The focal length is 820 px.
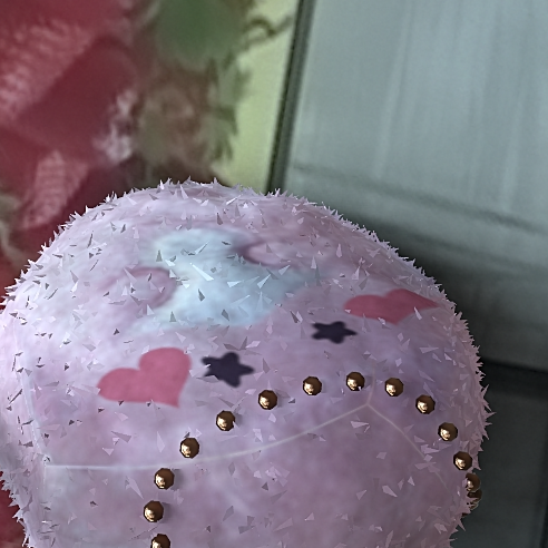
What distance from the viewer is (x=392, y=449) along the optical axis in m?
0.10

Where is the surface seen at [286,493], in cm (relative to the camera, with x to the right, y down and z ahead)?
(0.1, 2.4, 9.1)

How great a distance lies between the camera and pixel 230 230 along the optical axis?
11.1 cm

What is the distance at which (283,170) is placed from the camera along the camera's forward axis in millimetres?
143

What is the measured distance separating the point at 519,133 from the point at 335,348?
6.6 centimetres

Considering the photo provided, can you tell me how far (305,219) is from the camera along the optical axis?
116 millimetres

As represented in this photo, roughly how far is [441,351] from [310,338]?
0.02m

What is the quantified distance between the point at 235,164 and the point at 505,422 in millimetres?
64

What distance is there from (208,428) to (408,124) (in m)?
0.07

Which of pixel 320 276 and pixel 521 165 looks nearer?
pixel 320 276

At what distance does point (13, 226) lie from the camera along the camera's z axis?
0.469ft

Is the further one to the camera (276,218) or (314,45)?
(314,45)

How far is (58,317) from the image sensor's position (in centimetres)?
10.3

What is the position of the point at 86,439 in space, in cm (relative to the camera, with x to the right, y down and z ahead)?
(-2.1, 1.9, 9.3)

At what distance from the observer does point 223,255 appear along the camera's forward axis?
10.7 cm

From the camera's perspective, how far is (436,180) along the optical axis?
144 millimetres

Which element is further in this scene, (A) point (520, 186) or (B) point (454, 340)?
(A) point (520, 186)
